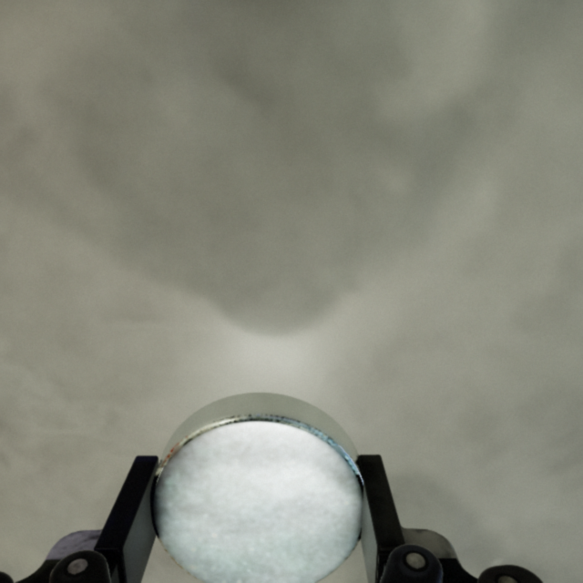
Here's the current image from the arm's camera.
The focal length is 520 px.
Prompt: Distance from the round lid seen at (x=210, y=504) to the point at (x=563, y=577) (centimetres)? No need to be exact.
Response: About 25 centimetres

Prompt: Distance from the point at (x=111, y=152) to the point at (x=447, y=79) (centimetres)? No need to be exact.
Response: About 15 centimetres

Prompt: Distance from the point at (x=406, y=138) to the point at (x=347, y=576) (centimetres)? No need to be exact.
Response: About 24 centimetres

Prompt: Distance from the point at (x=93, y=163) to the point at (x=224, y=404) (centimetres)? No need to be exact.
Response: About 14 centimetres

Prompt: What's the distance to the round lid seen at (x=210, y=504) from the camera position (centimetres)? No need to be exact.
Response: About 15 centimetres

Prompt: Tell me the distance from the camera to the point at (x=406, y=138). (Unit: centimetres) No need to be exact.
Response: About 22 centimetres

Prompt: How much further from the lens than the point at (x=93, y=163) is the point at (x=563, y=577) (centimetres)? No need to be exact.
Response: About 7 centimetres

Prompt: Nearer to camera: the point at (x=447, y=79), or the point at (x=224, y=404)?
Response: The point at (x=224, y=404)

